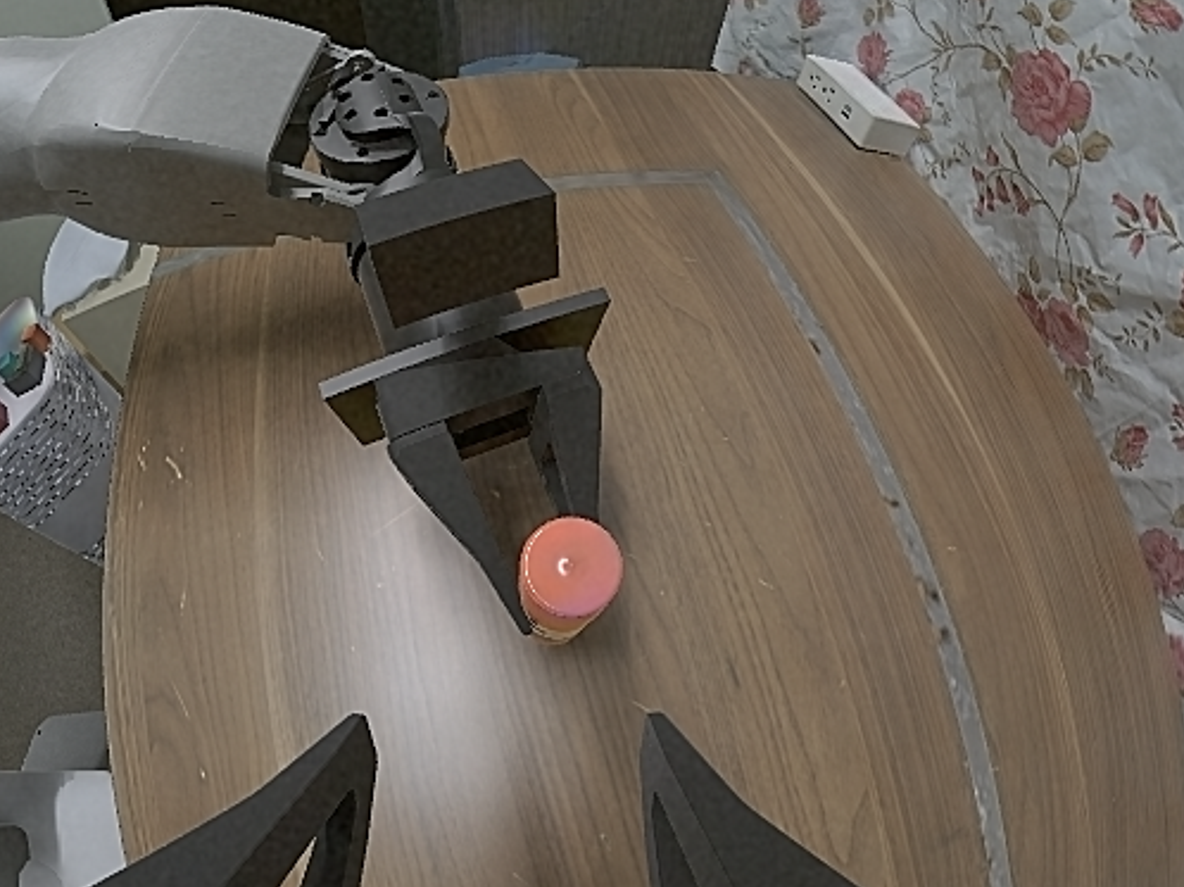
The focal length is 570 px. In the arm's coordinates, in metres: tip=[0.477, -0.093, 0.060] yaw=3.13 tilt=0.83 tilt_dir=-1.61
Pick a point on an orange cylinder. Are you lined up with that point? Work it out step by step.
Orange cylinder: at (586, 555)
Where the gripper would land if lowered straight down: (518, 734)
Offset right in the image ≈ 0.019 m
Offset up in the image ≈ 0.045 m
Image right, in the arm's axes = (cos(yaw), sin(yaw)) = (cos(3.13), sin(3.13)) = (-1.000, 0.012)
Image up, in the arm's axes = (-sin(yaw), cos(yaw)) = (-0.012, -1.000)
Move = offset right × image right + offset up × image up = 0.019 × (-1.000, 0.012) + 0.045 × (-0.012, -1.000) = (-0.020, -0.045) m
Target = tip + move = (0.477, -0.093) + (-0.020, -0.045) = (0.457, -0.138) m
Length of the move = √((-0.020)² + (-0.045)²) = 0.049 m
Lined up (within 0.02 m)? 0.049 ≥ 0.02, so no
